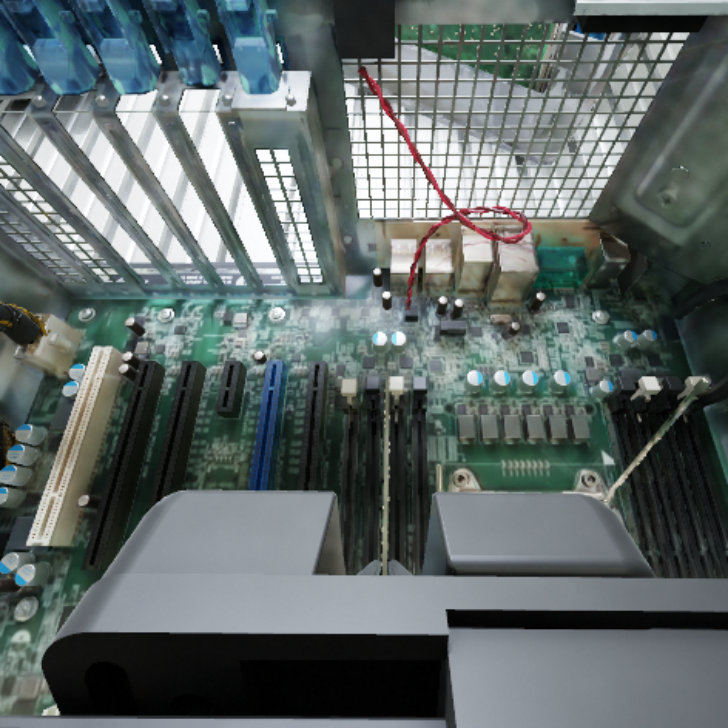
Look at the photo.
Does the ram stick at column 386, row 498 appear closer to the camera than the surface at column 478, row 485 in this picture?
Yes.
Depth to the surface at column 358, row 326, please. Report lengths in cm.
23 cm.
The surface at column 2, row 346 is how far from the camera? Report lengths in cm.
22 cm.
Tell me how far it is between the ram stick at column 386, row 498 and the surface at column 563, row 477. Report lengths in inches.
4 in.
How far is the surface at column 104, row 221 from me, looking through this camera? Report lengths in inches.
12 in.
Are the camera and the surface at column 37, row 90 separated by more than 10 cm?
Yes.
